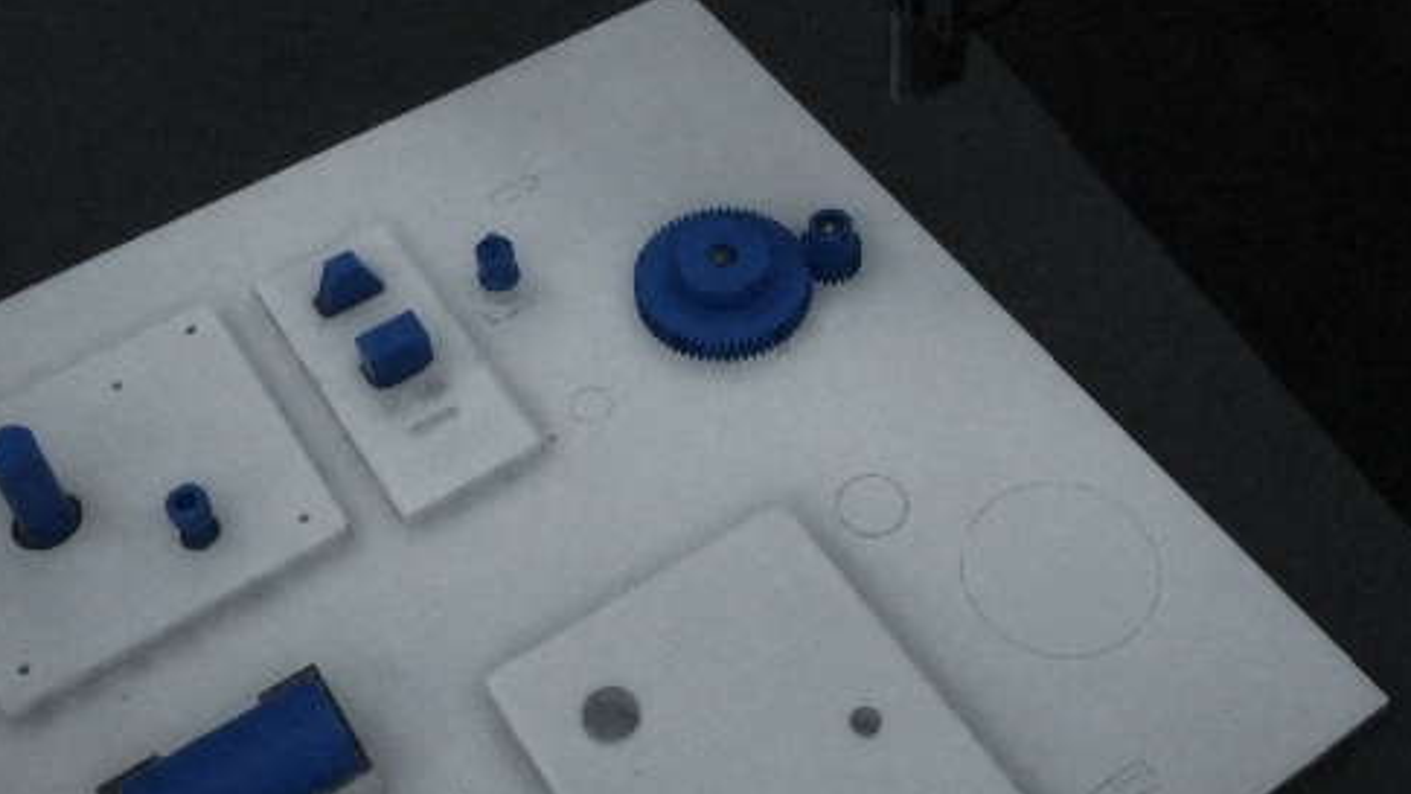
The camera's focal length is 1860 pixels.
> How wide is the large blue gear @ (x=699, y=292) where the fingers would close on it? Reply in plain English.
About 6.1 centimetres.
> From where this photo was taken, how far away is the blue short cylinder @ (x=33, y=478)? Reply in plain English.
Roughly 55.6 centimetres from the viewpoint.
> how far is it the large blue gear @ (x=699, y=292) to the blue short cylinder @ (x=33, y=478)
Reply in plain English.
Best guess: 21.6 centimetres.
